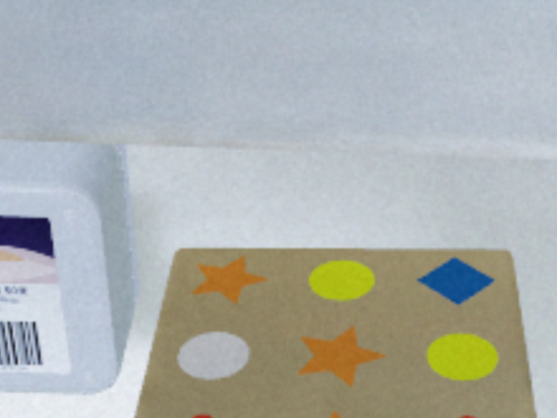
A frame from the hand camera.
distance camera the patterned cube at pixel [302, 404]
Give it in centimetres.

The depth is 16.4 centimetres.

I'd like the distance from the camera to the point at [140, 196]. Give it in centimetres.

About 29.3 centimetres from the camera.

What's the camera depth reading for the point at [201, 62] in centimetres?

Estimated at 20.3 centimetres.

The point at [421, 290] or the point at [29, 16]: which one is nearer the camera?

Going with the point at [421, 290].

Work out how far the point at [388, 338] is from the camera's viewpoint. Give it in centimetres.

About 17.4 centimetres.

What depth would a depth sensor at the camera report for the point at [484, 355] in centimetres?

Maybe 17.0 centimetres.

